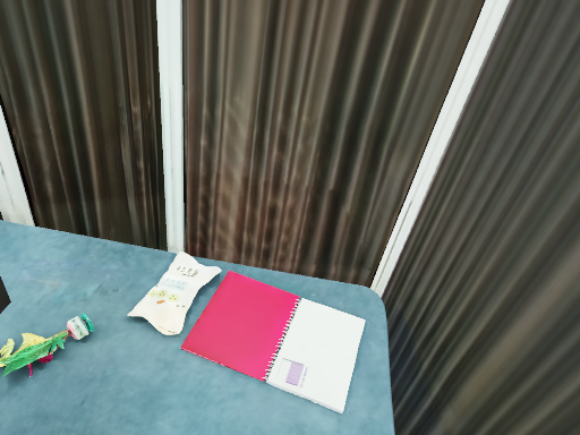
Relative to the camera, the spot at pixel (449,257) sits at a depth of 81.5 cm.
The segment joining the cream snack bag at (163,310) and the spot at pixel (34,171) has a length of 54.7 cm.
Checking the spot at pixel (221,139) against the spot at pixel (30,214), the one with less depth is the spot at pixel (221,139).
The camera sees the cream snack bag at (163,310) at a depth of 78.8 cm.
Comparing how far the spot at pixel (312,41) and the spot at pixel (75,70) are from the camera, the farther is the spot at pixel (75,70).
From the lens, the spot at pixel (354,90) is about 73.9 cm away.
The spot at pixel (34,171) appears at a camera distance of 103.1 cm.
